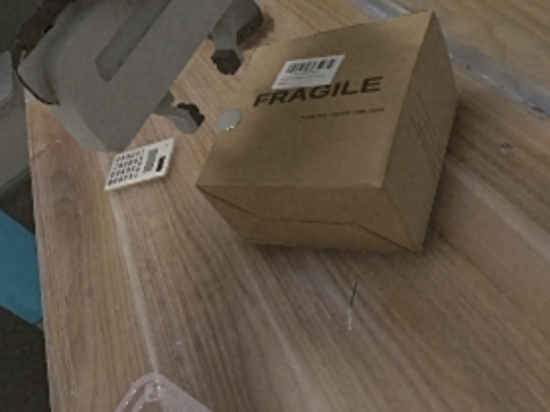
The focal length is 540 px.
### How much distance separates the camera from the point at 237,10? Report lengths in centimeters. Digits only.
65.2

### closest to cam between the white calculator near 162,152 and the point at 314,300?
point at 314,300

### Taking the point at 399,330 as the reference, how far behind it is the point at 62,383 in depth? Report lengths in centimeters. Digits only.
9.3

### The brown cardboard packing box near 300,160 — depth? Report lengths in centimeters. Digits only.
37.3

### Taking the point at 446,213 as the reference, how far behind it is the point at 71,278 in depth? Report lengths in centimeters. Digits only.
13.4

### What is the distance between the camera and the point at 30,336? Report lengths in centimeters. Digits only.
88.7

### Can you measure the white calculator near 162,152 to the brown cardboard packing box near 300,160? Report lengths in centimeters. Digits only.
26.4

